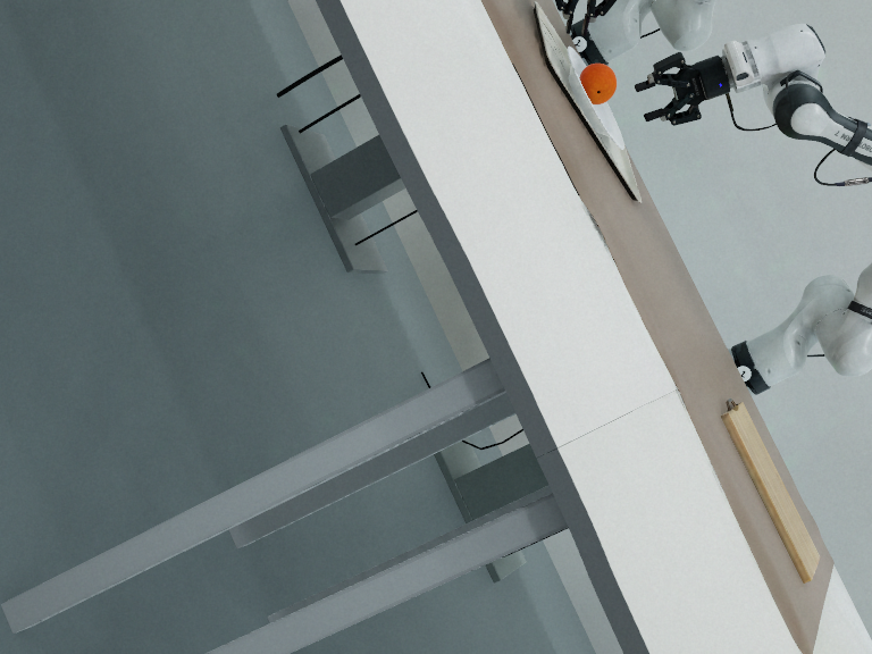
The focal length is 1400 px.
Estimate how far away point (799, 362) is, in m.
3.05
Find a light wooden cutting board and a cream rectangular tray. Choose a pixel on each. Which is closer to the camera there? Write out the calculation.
Light wooden cutting board: at (799, 541), depth ≈ 251.5 cm
Cream rectangular tray: at (619, 167), depth ≈ 276.9 cm
Depths: 251.5 < 276.9
Answer: light wooden cutting board
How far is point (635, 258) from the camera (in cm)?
244.4
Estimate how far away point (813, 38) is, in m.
2.62
